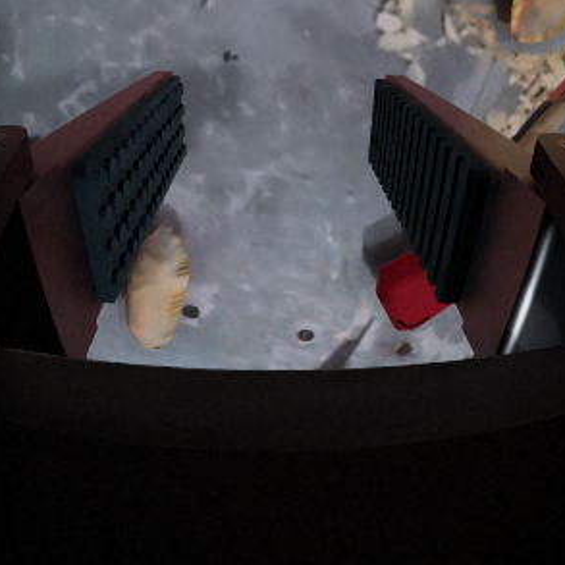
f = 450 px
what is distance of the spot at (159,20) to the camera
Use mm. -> 149
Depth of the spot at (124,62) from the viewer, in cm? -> 15.9
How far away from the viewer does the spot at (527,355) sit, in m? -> 0.024
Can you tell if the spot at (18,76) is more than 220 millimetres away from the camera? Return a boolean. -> False
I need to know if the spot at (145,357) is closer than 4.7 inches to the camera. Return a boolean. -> False
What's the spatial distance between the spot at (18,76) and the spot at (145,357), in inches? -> 6.7
